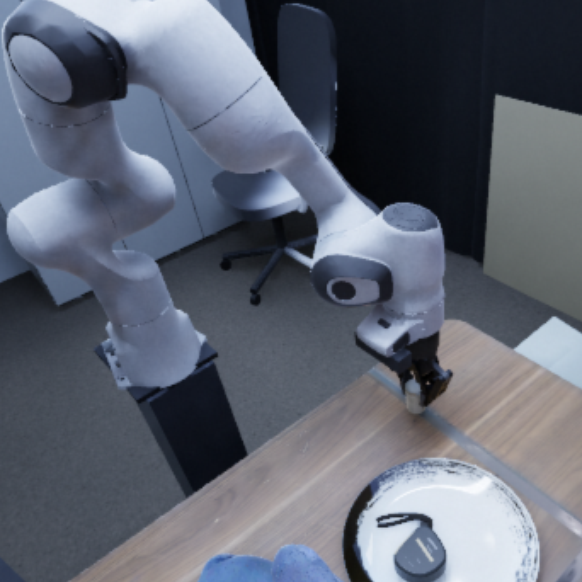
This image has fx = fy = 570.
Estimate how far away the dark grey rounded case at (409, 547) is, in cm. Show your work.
Physical size: about 6.4 cm
Edges: (393, 554), (437, 536)
Apparent size = sqrt((437 - 393)^2 + (554 - 536)^2) = 48 px
Distance from the camera = focal length * physical size / apparent size = 570 * 6.4 / 48 = 76.0 cm
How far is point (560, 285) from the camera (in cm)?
234.5
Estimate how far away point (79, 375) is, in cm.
239.6
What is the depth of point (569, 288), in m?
2.320
